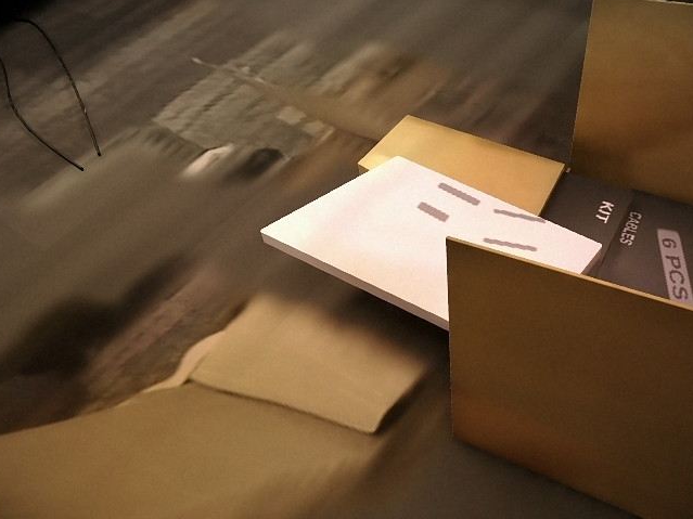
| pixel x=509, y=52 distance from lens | 1.50 m. |
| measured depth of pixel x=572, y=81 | 1.40 m. |
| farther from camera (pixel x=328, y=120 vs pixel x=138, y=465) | Pixel x=328, y=120. |
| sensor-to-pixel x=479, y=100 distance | 1.40 m. |
